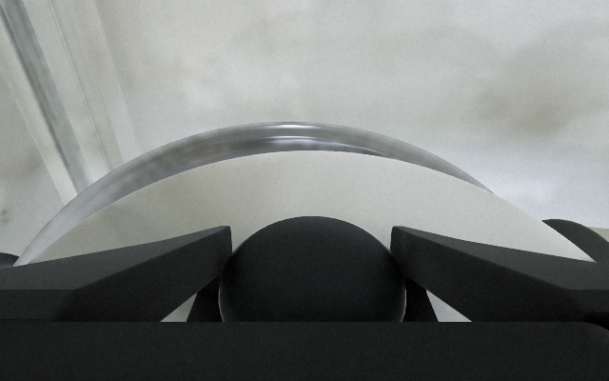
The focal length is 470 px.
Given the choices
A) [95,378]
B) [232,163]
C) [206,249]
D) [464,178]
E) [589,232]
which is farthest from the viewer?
[464,178]

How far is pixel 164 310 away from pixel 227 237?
0.05 meters

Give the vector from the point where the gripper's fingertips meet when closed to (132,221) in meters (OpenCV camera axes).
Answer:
(-0.063, -0.004, 0.045)

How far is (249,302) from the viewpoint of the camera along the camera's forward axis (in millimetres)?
97

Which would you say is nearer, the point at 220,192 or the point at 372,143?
the point at 220,192

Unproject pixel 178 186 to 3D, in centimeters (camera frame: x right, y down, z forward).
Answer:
(-5.0, -0.2, 18.7)

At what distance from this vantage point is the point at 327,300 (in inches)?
3.77

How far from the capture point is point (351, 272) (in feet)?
0.33

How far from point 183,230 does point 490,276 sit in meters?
0.11

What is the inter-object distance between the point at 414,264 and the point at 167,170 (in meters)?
0.22

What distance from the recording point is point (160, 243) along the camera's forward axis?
0.08 m

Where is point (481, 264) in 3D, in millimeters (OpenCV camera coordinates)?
(24, 10, 65)

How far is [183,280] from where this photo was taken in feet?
0.26

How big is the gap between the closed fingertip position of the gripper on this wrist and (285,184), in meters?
0.06

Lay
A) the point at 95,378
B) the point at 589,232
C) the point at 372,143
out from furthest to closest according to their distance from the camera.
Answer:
the point at 372,143, the point at 589,232, the point at 95,378

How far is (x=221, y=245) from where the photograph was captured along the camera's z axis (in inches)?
4.19

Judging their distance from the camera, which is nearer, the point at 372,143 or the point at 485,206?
the point at 485,206

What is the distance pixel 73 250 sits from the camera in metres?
0.16

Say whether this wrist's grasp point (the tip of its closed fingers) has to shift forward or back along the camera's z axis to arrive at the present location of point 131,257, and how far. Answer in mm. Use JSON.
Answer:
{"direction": "back", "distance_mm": 57}

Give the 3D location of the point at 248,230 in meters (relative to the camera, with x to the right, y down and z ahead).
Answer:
(-0.018, 0.013, 0.149)

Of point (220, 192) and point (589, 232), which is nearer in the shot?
point (220, 192)

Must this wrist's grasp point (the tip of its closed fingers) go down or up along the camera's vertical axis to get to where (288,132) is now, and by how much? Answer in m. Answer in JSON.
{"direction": "up", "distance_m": 0.053}

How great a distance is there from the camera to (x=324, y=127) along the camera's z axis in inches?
12.13

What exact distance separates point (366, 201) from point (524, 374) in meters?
0.13

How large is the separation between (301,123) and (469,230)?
172 millimetres

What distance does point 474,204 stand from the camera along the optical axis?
0.18 m
